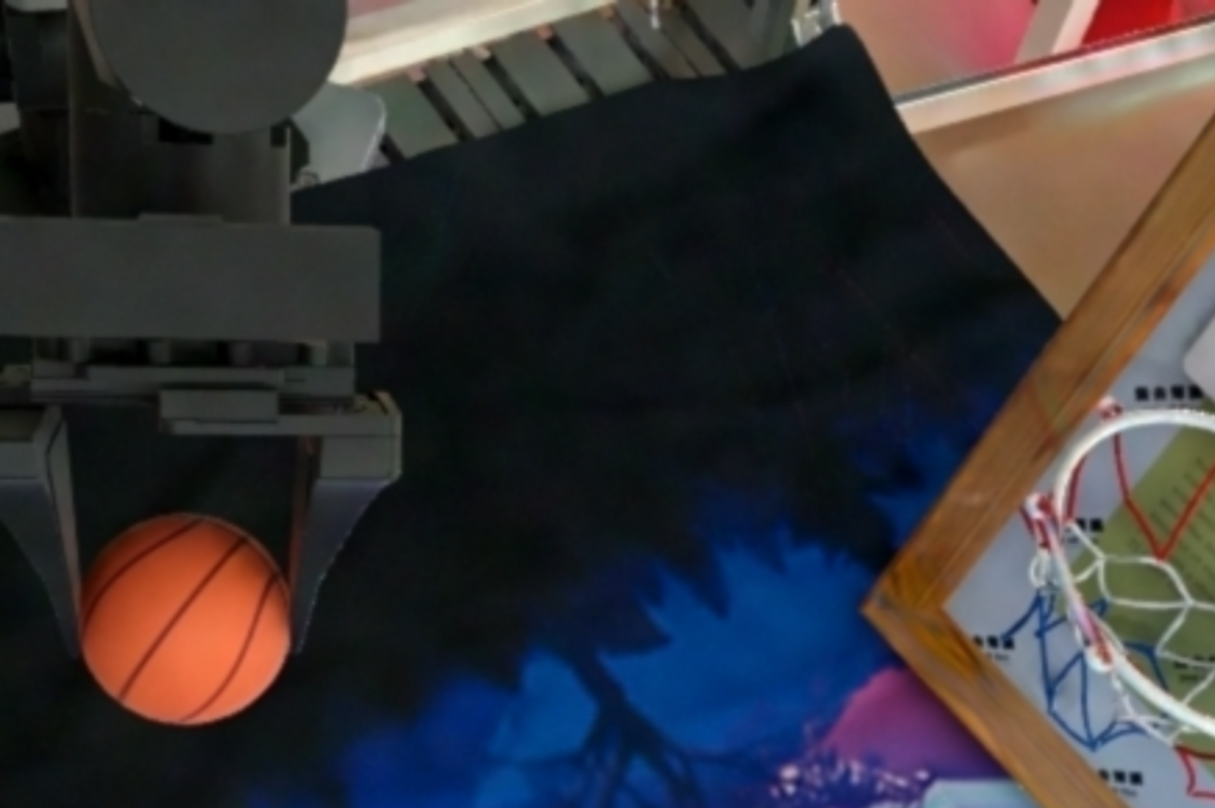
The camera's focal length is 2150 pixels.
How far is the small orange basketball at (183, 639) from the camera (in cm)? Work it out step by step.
Actual span ≈ 6.2 cm
Edges: (183, 512), (183, 723)
Span in pixels = 723 − 512 = 211 px
Distance = focal length × actual span ÷ span in pixels = 2150 × 6.2 ÷ 211 = 63.2 cm
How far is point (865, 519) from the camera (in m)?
1.033
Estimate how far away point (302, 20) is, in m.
0.484
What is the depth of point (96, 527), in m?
0.945
